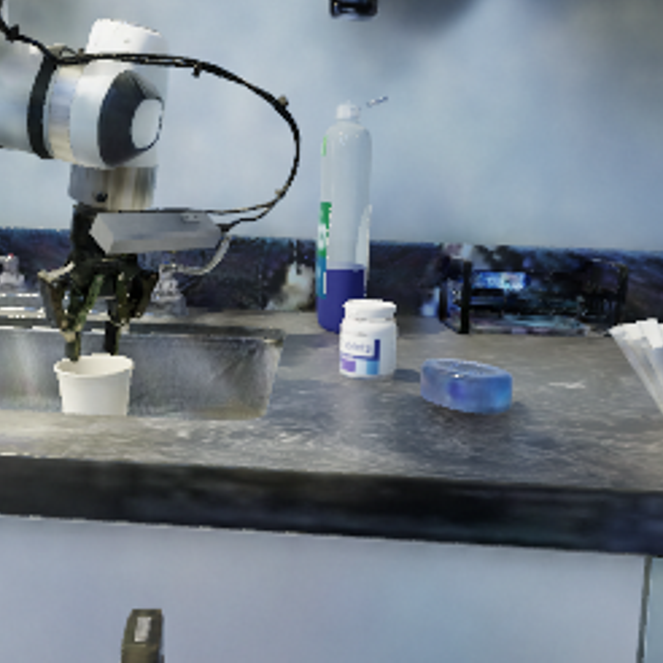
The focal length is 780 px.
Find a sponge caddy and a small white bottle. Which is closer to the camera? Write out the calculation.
Sponge caddy: pixel (586, 297), depth ≈ 89.6 cm
Small white bottle: pixel (362, 343), depth ≈ 66.1 cm
Depths: 66.1 < 89.6
Answer: small white bottle
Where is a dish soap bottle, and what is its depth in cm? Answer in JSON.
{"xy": [338, 230], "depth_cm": 87.2}
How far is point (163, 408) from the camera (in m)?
0.940
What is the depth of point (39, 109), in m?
0.657
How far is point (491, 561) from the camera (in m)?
0.451
